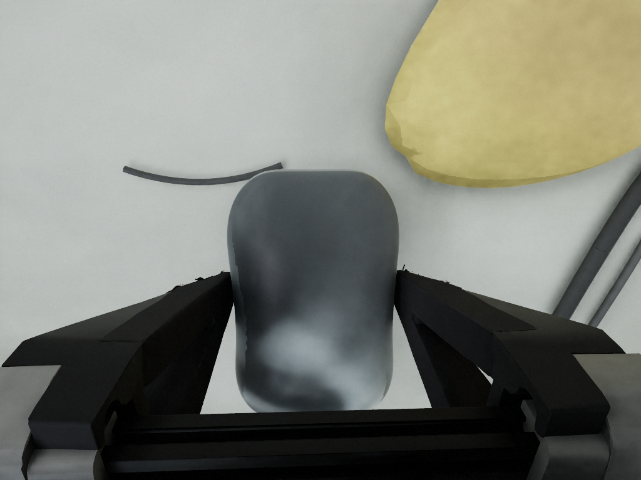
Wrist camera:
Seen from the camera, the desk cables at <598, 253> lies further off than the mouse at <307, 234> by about six centimetres.
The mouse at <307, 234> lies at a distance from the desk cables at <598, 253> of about fifteen centimetres.
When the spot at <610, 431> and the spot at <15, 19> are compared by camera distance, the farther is the spot at <15, 19>.
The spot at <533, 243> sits twenty-one centimetres from the camera.
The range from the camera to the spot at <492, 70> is fifteen centimetres.
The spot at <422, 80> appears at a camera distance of sixteen centimetres.
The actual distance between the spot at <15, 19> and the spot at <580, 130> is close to twenty-two centimetres.
